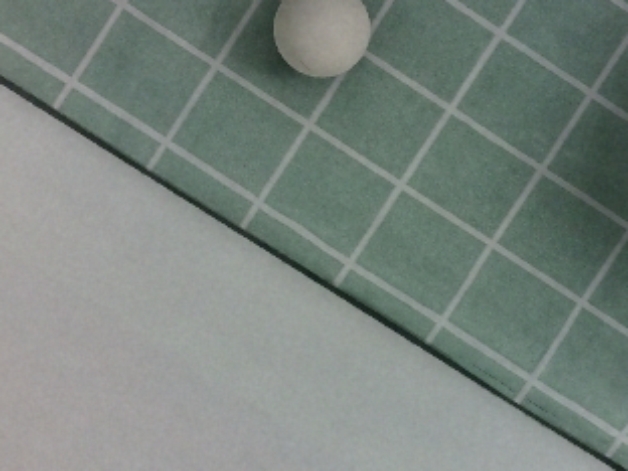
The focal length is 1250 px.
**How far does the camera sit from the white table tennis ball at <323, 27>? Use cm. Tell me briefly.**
Around 50.2 centimeters.

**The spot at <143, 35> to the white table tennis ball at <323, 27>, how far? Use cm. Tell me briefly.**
Approximately 8.7 centimeters.

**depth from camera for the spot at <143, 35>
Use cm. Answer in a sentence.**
That's 54.3 centimeters.

